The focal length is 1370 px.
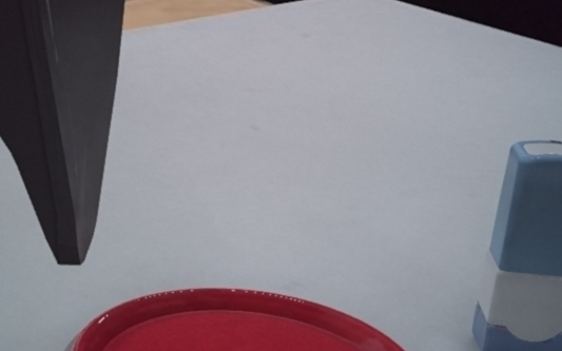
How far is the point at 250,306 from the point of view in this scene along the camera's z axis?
32.8 centimetres

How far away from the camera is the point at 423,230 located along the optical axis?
424 millimetres

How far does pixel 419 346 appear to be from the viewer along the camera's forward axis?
13.73 inches

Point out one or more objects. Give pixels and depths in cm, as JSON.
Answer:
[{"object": "blue white block", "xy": [488, 342], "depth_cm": 34.3}]

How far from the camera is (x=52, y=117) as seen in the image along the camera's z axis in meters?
0.220

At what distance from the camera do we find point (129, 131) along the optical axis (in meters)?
0.476

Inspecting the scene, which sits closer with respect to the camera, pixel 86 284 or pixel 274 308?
pixel 274 308

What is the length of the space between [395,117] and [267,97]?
0.051 metres

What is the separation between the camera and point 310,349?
0.311 m

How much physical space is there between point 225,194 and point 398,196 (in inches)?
2.31

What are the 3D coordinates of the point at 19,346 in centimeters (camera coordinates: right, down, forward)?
(-6.2, 4.0, 32.2)

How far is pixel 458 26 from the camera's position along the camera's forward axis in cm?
68.8

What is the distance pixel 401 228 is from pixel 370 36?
23.9cm

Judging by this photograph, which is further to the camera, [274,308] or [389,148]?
[389,148]

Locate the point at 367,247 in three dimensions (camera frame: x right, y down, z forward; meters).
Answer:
(0.026, 0.021, 0.406)

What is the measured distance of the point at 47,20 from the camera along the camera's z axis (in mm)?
209

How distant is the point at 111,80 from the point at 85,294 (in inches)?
4.48

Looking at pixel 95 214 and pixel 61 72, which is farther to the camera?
pixel 95 214
